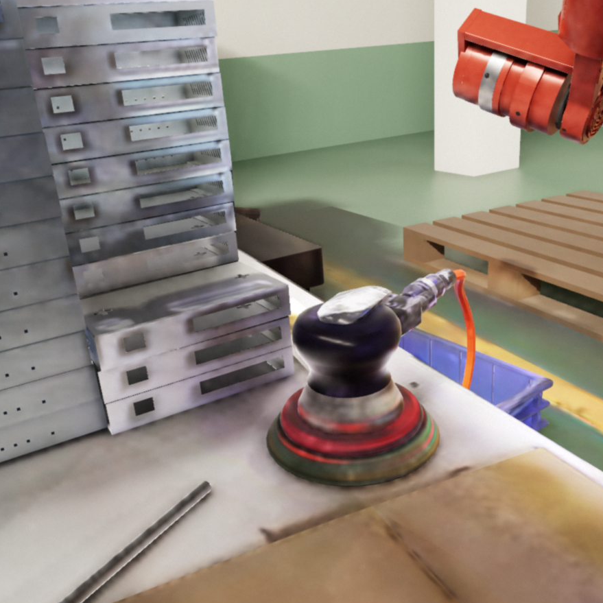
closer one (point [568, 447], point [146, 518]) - Point [146, 518]
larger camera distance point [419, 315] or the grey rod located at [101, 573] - Point [419, 315]
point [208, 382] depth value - 56.9 cm
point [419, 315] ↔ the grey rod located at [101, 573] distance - 27.4 cm
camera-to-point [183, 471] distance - 44.5 cm
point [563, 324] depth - 197.9 cm
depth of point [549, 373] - 170.5 cm
